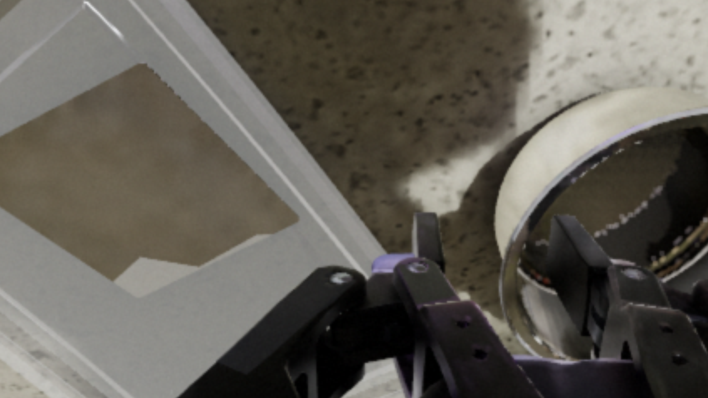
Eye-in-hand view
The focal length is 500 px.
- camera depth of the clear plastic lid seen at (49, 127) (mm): 172
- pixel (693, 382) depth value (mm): 78
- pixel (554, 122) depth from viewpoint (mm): 166
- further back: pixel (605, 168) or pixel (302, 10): pixel (605, 168)
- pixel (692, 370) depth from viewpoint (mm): 80
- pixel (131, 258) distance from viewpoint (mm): 200
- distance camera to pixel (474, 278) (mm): 214
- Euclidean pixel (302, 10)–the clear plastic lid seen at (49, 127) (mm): 91
